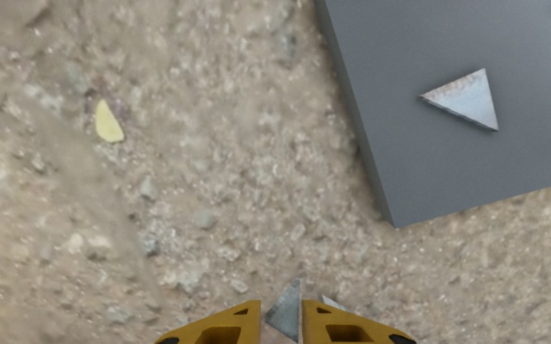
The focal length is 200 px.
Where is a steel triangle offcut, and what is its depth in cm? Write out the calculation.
Location: (274, 317)
Edge pixels: (270, 308), (298, 309)
Apparent span = √((298 − 270)² + (309 − 308)²) = 28 px
Physical span ≈ 1.1 cm
Distance = focal length × physical span ÷ apparent span = 200 × 1.1 ÷ 28 = 7.9 cm
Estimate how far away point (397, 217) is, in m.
0.107
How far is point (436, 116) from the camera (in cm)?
9.9
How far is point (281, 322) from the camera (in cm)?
7.6
